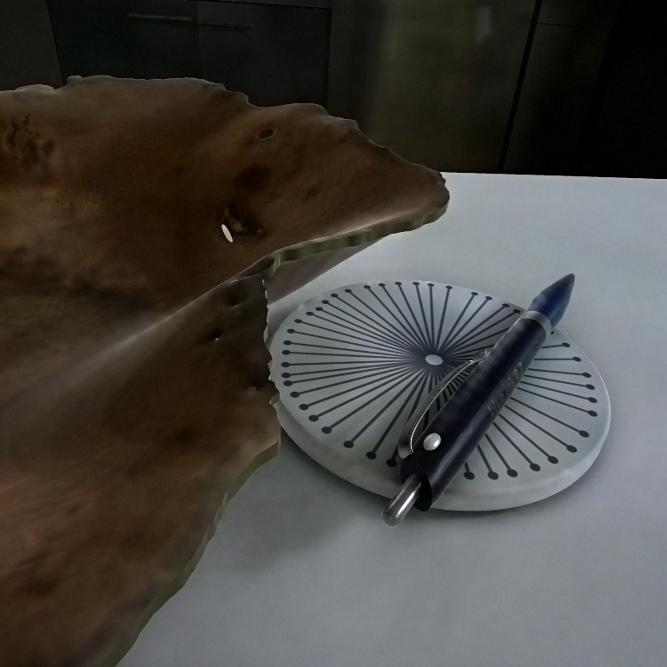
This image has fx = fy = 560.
Is the point at (301, 206) at a shallower depth than the dark blue pen at (473, 410)? Reply YES or NO.
Answer: NO
Say which is nearer to the lens: the point at (333, 381) or the point at (208, 643).
Answer: The closer one is the point at (208, 643).
what is distance of the point at (334, 458) to the camera
Answer: Depth: 13.8 centimetres.
Along the viewing direction, how far away is the point at (57, 190)?
Answer: Estimated at 21.8 centimetres.
Checking: how far is the point at (511, 348) from my camera right now?
Answer: That's 16.1 centimetres.
How far is the point at (0, 306) from me, looking through this camera?
Answer: 18.4 centimetres, roughly.
